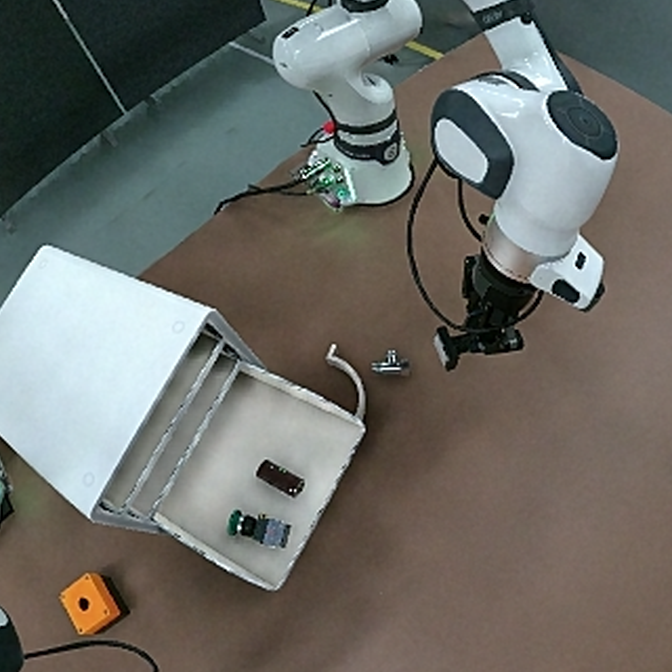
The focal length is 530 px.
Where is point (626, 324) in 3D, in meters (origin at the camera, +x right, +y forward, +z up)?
(0.497, 0.808, 0.020)

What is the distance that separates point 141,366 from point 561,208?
18.54 inches

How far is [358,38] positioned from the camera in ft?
2.261

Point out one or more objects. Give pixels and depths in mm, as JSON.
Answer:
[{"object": "white drawer cabinet", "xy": [82, 381], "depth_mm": 590}]

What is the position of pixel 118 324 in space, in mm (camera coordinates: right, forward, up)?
(-269, 615, 15)

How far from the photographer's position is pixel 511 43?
464 millimetres

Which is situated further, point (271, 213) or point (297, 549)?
point (271, 213)

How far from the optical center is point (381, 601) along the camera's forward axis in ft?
2.256

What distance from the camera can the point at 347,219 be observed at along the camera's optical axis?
1.006 metres

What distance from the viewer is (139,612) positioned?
2.386 feet

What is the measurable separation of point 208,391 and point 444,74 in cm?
95.9

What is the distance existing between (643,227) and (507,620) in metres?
0.735

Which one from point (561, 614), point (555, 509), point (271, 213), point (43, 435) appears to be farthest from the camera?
point (271, 213)

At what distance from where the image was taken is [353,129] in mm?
841

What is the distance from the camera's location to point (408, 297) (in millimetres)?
905

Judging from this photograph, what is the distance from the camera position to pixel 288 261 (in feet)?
3.231

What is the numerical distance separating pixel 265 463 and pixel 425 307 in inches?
15.13

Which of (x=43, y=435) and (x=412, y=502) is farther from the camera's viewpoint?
(x=412, y=502)
